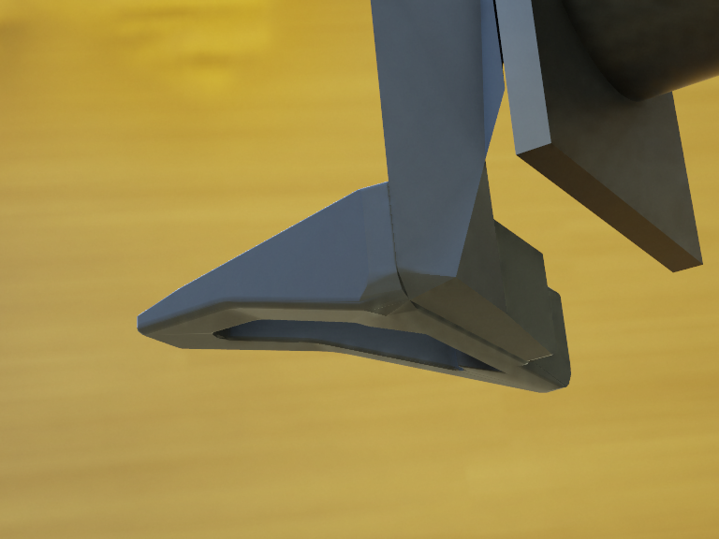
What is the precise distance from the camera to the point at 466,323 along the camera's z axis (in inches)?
9.07

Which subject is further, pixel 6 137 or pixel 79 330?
pixel 6 137

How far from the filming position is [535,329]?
245 mm

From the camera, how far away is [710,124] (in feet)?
4.55

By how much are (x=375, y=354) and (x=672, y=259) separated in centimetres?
5.8

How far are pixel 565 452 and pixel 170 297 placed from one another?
95.4 centimetres

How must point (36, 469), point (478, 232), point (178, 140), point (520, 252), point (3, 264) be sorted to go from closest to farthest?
point (478, 232) → point (520, 252) → point (36, 469) → point (3, 264) → point (178, 140)

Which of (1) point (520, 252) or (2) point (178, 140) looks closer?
(1) point (520, 252)

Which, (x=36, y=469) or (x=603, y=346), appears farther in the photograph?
(x=603, y=346)

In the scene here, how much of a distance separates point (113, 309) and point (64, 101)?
0.743ft

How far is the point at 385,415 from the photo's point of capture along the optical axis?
1.19m

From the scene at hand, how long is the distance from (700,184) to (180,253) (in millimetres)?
492

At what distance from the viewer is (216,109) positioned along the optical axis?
4.384ft

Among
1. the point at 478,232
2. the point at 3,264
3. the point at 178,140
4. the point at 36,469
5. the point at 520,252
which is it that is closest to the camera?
the point at 478,232

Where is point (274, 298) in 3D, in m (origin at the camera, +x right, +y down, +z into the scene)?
(-0.014, 0.005, 0.241)

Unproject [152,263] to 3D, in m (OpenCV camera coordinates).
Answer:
(-0.180, -0.005, 1.243)

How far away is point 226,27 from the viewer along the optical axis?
4.555 feet

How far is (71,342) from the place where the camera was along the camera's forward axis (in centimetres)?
119.5

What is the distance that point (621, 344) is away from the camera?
1.25 metres

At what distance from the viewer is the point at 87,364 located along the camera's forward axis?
118.6 cm

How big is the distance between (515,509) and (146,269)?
0.38 m

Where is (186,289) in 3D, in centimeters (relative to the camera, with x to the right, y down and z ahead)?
(-3.2, 0.4, 26.5)

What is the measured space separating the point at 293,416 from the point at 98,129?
336 mm
